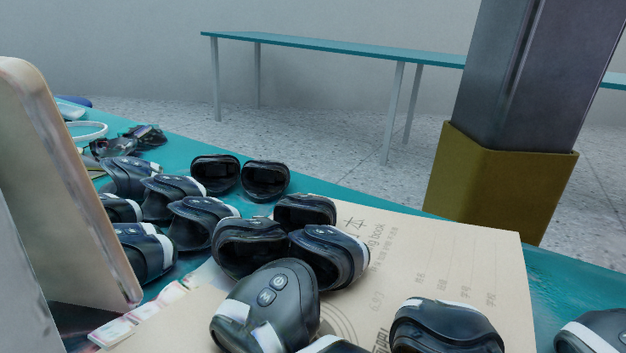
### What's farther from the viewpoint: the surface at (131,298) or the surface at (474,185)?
the surface at (474,185)

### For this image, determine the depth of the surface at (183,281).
approx. 9.3in

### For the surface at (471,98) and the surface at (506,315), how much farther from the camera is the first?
approx. 13.1in

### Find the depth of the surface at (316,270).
approx. 9.8in

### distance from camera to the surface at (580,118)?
approx. 19.1in

